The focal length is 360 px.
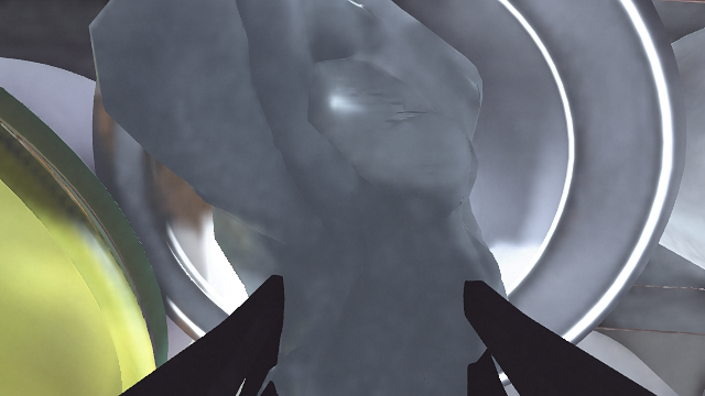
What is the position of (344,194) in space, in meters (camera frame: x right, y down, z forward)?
(-0.002, -0.001, 0.089)

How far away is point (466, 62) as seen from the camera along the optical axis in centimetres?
10.0

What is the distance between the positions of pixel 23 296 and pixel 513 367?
178mm

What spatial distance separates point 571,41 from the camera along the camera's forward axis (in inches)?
5.17

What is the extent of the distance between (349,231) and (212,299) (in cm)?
11.3

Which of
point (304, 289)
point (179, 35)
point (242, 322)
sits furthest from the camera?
point (304, 289)

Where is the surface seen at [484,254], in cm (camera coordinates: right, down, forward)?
(3.6, 1.6, 9.7)

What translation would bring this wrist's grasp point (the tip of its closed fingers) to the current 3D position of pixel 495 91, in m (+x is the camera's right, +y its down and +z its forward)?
(0.054, -0.071, 0.031)

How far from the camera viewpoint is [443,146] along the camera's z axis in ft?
0.220

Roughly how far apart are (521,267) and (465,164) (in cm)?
11.8

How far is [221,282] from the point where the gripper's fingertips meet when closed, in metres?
0.093

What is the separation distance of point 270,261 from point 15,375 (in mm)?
150

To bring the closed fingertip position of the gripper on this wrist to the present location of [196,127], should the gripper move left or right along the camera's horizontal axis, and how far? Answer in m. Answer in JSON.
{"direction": "left", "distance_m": 0.030}

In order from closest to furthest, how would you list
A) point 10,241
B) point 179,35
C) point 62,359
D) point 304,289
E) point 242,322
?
point 179,35 < point 242,322 < point 304,289 < point 10,241 < point 62,359

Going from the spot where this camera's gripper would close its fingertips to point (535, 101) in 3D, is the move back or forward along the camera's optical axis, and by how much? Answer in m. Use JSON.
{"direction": "forward", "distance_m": 0.032}

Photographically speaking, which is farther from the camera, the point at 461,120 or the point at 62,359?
the point at 62,359

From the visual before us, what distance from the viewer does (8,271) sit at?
5.43 inches

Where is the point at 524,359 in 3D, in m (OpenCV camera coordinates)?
(0.031, 0.029, 0.064)

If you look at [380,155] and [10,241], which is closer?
[380,155]

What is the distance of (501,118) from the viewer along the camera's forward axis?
14.9 centimetres

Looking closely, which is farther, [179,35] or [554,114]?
[554,114]

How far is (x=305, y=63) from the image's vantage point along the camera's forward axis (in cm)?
7.2

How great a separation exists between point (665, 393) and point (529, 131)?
8.27 inches

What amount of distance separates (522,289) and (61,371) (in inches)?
8.33

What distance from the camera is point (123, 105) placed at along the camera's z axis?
0.165ft

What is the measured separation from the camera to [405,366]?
0.317 ft

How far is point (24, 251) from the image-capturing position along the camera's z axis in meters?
0.134
